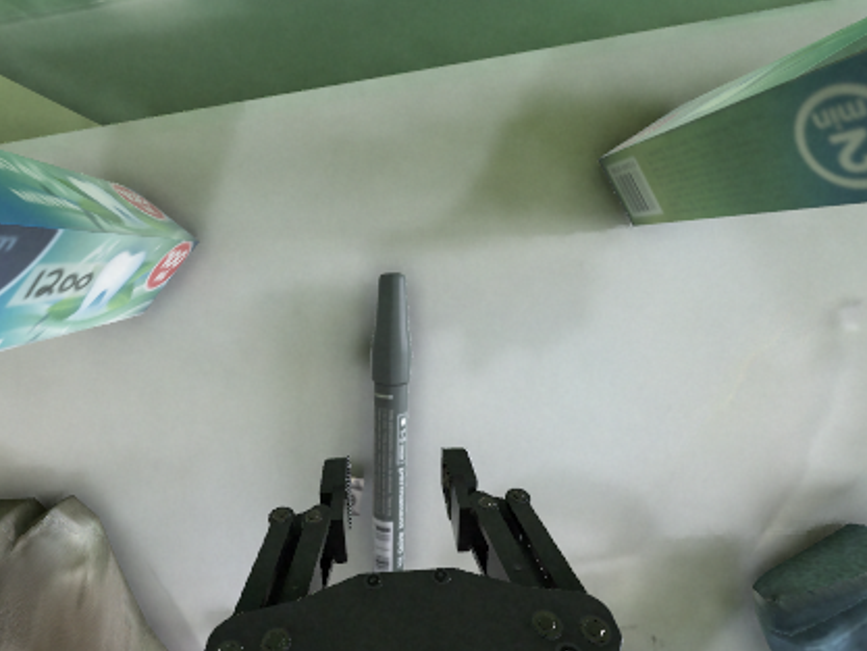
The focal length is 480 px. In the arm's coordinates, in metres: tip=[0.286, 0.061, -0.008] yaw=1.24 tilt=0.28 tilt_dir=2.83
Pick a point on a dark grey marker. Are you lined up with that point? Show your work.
Dark grey marker: pixel (385, 444)
Spot straight below the gripper: (393, 439)
Gap right in the picture ≈ -0.003 m
Gap up in the picture ≈ -0.002 m
Picture right, in the arm's axes = (cos(yaw), sin(yaw)) = (cos(1.24), sin(1.24)) = (0.325, 0.946)
Picture up, in the arm's axes = (-sin(yaw), cos(yaw)) = (-0.946, 0.325)
Move = gap right · picture right + gap up · picture up = -0.003 · (0.325, 0.946) + (-0.002) · (-0.946, 0.325) = (0.001, -0.003) m
Target = tip + move = (0.286, 0.061) + (0.001, -0.003) = (0.287, 0.058) m
Distance to move = √(0.001² + (-0.003)²) = 0.003 m
Lined up (within 0.02 m)? 0.003 < 0.02, so yes
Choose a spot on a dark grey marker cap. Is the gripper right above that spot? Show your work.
Dark grey marker cap: pixel (398, 342)
Spot straight below the gripper: (393, 439)
Gap right in the picture ≈ 0.005 m
Gap up in the picture ≈ 0.041 m
Picture right, in the arm's axes = (cos(yaw), sin(yaw)) = (cos(1.24), sin(1.24)) = (0.325, 0.946)
Picture up, in the arm's axes = (-sin(yaw), cos(yaw)) = (-0.946, 0.325)
Move = gap right · picture right + gap up · picture up = 0.005 · (0.325, 0.946) + 0.041 · (-0.946, 0.325) = (-0.037, 0.018) m
Target = tip + move = (0.286, 0.061) + (-0.037, 0.018) = (0.249, 0.079) m
Distance to move = √((-0.037)² + 0.018²) = 0.041 m
Lined up (within 0.02 m)? 0.041 ≥ 0.02, so no
